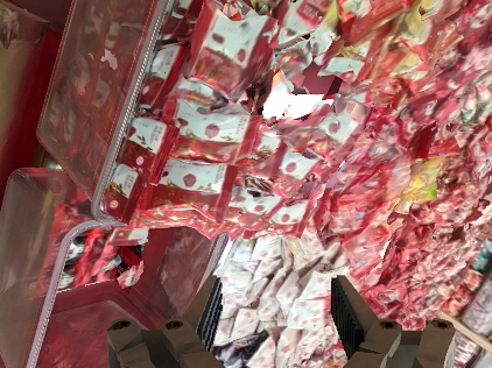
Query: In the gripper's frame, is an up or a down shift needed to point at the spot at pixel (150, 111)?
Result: up
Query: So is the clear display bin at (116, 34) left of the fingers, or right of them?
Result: left
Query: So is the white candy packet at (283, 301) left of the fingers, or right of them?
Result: right
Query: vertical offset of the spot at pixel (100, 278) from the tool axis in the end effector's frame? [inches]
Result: 3.8 in down
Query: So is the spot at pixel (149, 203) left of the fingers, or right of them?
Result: left
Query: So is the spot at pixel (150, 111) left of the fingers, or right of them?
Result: left
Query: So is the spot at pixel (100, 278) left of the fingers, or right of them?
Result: left
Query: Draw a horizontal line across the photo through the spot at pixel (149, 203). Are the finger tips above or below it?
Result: below
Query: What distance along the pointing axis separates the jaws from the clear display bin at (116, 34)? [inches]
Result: 3.9 in
